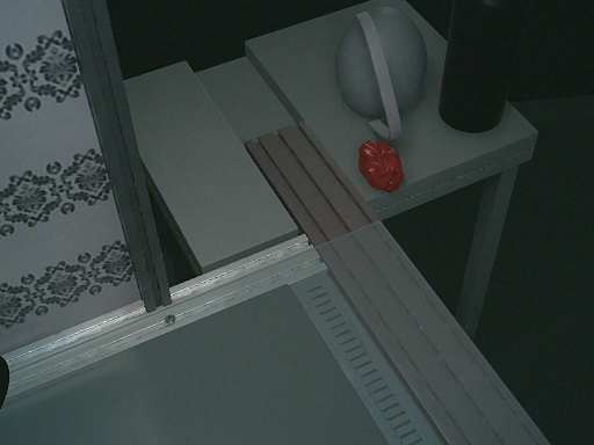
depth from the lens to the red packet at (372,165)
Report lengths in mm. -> 1057 mm
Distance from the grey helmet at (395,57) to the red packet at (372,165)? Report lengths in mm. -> 142 mm
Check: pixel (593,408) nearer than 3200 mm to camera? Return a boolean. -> True
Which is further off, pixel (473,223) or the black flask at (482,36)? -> Pixel (473,223)
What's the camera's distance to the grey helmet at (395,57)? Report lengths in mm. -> 1079 mm
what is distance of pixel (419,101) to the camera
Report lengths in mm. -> 1185 mm
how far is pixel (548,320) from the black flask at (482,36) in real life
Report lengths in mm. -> 1010 mm
